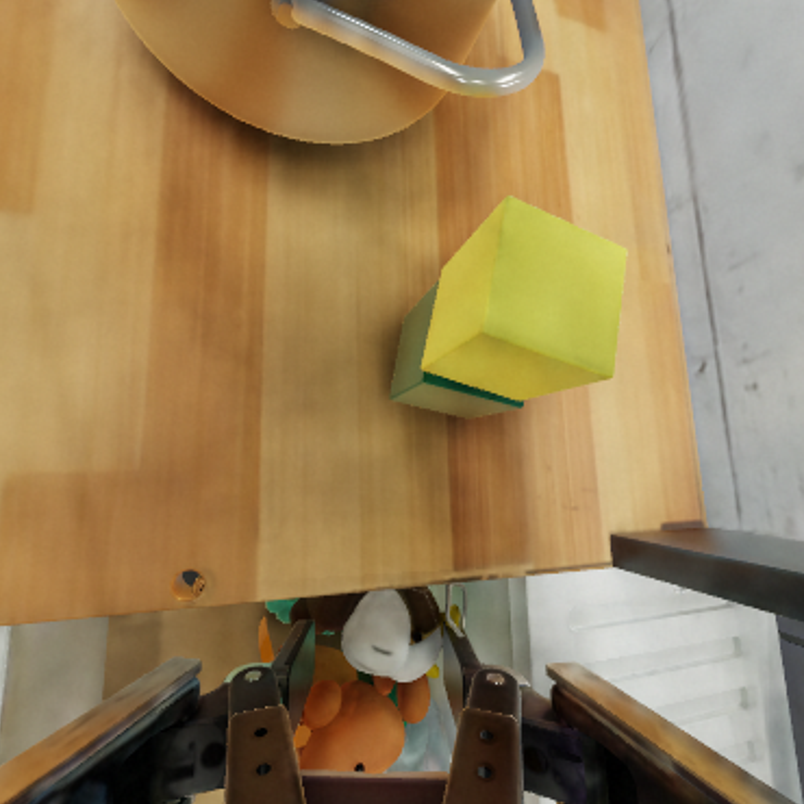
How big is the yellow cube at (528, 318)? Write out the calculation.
Actual span ≈ 4.2 cm
Opposite edges: (511, 399), (551, 215)
Apparent span = sqrt((551 - 511)^2 + (399 - 215)^2) = 188 px
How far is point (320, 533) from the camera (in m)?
0.111
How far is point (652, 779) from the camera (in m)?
0.070
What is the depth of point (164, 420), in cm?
10.4
